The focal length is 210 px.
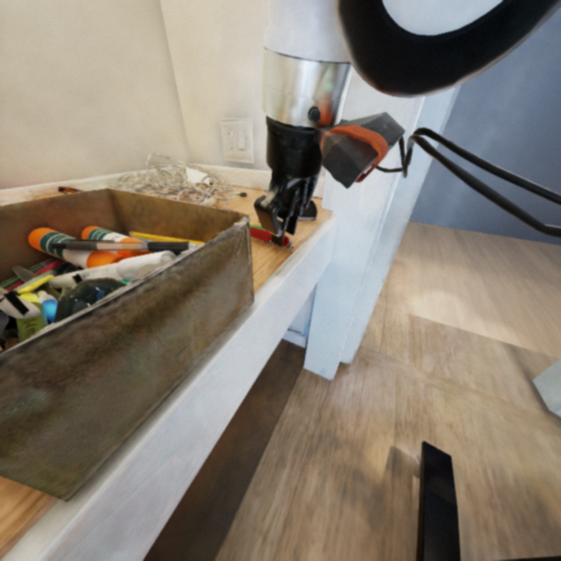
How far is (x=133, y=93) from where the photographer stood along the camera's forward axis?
0.607 m

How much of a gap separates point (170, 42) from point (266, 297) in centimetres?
89.4

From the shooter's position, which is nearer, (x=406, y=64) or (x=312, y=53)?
(x=406, y=64)

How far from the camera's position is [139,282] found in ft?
0.382

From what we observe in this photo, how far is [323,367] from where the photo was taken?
931mm

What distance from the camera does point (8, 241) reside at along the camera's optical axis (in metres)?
0.216

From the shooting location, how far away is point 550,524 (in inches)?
24.03

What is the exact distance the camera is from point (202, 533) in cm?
58.1

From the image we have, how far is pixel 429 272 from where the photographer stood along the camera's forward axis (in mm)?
1720

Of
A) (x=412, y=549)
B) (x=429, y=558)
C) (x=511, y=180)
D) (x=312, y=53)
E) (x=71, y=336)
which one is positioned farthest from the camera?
(x=412, y=549)

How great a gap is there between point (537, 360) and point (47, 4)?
6.949 ft

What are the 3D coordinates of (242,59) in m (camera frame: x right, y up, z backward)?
(-0.106, 0.614, -0.584)

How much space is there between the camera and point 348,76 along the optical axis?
0.191m

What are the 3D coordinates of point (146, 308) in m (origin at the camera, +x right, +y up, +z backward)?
(-0.077, -0.016, -0.122)

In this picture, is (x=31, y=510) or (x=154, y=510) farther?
(x=154, y=510)

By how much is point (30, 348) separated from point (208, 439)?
8.72 inches

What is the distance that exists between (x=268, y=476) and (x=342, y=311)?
1.917 feet

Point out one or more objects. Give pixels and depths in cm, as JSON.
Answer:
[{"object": "pen", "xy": [98, 244], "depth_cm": 20.9}, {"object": "tangled cables", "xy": [190, 191], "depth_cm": 60.0}]
